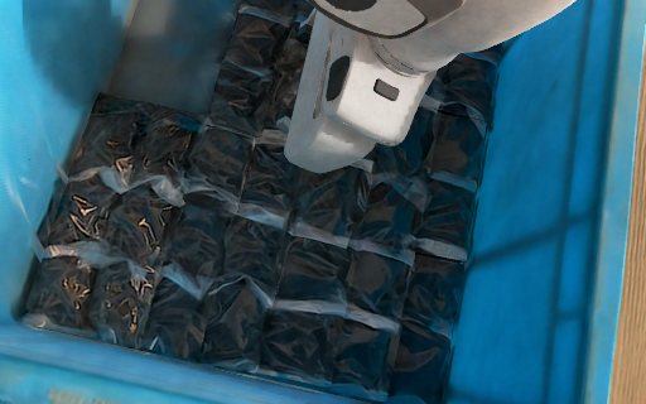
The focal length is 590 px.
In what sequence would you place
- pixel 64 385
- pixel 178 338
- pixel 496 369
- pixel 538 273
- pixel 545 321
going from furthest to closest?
pixel 178 338 → pixel 496 369 → pixel 538 273 → pixel 545 321 → pixel 64 385

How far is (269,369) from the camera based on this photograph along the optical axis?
504 mm

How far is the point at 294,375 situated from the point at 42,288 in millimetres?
230

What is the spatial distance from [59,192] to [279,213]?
0.650ft

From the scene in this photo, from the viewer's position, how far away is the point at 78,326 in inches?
19.80

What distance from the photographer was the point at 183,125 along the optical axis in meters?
0.553

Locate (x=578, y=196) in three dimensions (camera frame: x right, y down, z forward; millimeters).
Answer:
(155, -3, 356)

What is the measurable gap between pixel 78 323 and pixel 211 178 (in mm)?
170

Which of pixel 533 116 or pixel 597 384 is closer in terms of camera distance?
pixel 597 384

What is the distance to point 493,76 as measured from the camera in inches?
23.03

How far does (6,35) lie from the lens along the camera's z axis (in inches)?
15.66

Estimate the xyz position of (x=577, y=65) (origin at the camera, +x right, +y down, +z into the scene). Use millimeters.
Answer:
(175, -94, 403)

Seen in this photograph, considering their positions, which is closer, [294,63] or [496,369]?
[496,369]

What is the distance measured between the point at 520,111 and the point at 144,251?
0.349m

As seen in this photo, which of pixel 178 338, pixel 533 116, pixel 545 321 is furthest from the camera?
pixel 178 338

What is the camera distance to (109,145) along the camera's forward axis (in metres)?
0.541

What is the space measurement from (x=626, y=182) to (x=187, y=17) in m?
0.451

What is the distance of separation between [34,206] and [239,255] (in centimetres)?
17.5

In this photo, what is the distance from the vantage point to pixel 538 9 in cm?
32.5

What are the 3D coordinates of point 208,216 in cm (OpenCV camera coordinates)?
(-10.4, 1.3, 53.4)

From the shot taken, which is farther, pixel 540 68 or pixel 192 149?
pixel 192 149

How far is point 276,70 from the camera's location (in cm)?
56.2

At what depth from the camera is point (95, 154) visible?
53.7cm
